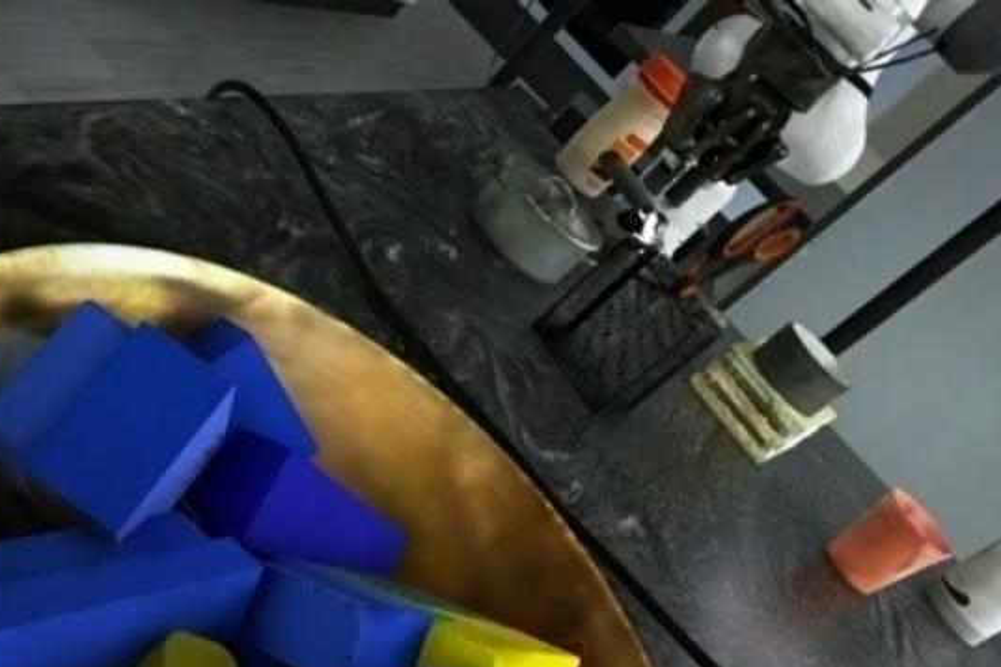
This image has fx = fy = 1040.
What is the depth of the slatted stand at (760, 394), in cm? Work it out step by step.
True span ≈ 12.1 cm
Endpoints: (723, 350), (798, 441)
Span in pixels = √((798 − 723)² + (441 − 350)²) = 118 px
Depth = focal length × true span ÷ span in pixels = 1040 × 12.1 ÷ 118 = 106.6 cm
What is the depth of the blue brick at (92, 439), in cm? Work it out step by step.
True span ≈ 7.7 cm
Endpoints: (37, 511), (171, 338)
Span in pixels = √((171 − 37)² + (511 − 338)²) = 219 px
Depth = focal length × true span ÷ span in pixels = 1040 × 7.7 ÷ 219 = 36.6 cm
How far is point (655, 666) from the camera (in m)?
0.643
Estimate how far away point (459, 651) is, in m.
0.357
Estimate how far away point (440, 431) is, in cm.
48.0
